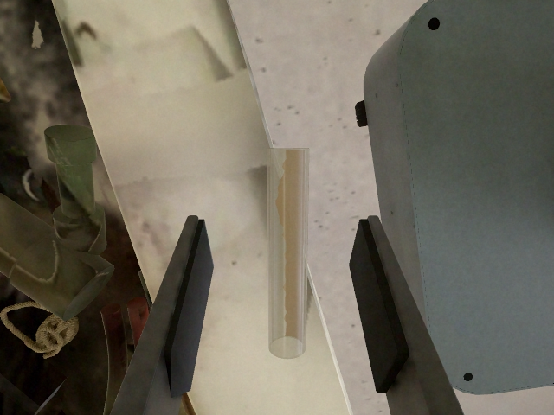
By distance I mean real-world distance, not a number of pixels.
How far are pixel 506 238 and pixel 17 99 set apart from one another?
48.9cm

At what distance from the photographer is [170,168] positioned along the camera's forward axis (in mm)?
155

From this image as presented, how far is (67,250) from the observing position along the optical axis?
0.643 feet

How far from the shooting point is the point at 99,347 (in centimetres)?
24.4

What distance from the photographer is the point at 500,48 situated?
13.37 inches

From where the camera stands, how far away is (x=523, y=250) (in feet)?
1.25

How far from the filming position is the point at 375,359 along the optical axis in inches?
3.99

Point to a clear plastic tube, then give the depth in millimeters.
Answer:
(284,306), 148 millimeters

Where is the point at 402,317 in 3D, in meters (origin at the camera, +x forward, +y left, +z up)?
(0.089, -0.035, -0.031)

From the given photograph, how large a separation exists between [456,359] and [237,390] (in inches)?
14.05

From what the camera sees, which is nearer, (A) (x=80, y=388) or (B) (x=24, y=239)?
(B) (x=24, y=239)

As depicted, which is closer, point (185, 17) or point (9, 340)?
point (185, 17)

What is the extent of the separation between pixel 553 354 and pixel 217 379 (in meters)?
0.46

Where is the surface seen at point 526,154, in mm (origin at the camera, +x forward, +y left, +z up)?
(360, -284, 60)

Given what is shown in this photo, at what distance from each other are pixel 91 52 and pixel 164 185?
6.8 centimetres

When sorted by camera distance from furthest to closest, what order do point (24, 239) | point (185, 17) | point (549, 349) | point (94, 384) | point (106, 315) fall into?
point (549, 349), point (94, 384), point (106, 315), point (24, 239), point (185, 17)

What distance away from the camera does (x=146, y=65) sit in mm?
146

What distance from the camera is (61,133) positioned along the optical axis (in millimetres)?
170
